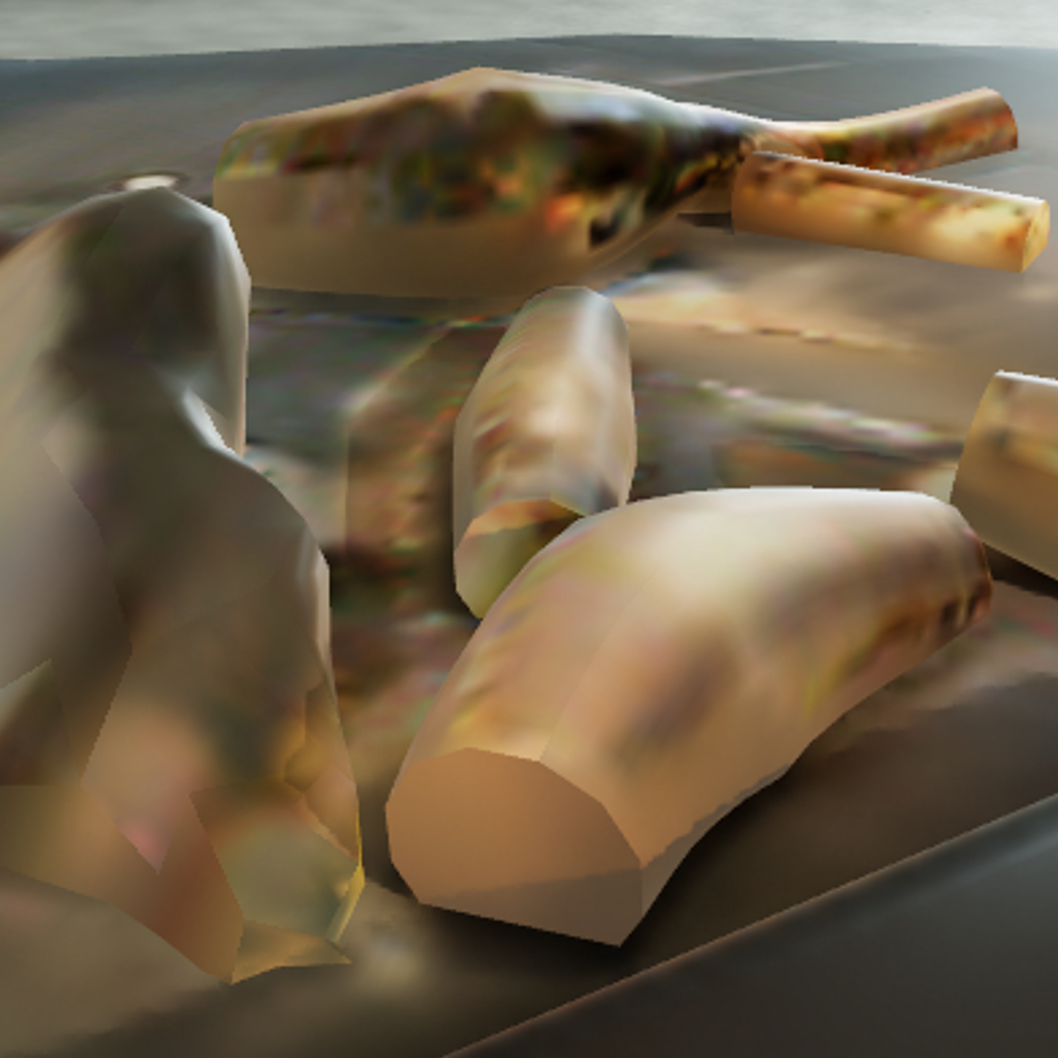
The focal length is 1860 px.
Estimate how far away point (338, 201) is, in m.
0.18
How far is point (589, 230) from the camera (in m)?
0.18
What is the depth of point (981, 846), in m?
0.08
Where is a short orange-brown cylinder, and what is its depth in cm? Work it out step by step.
Location: (927, 228)
Opposite edges: (734, 188), (1047, 235)
Span in the image = √((1047 - 734)² + (235 - 188)²) = 317 px
Physical span ≈ 3.1 cm
Distance = focal length · physical span / span in the image = 1860 · 3.1 / 317 = 18.2 cm
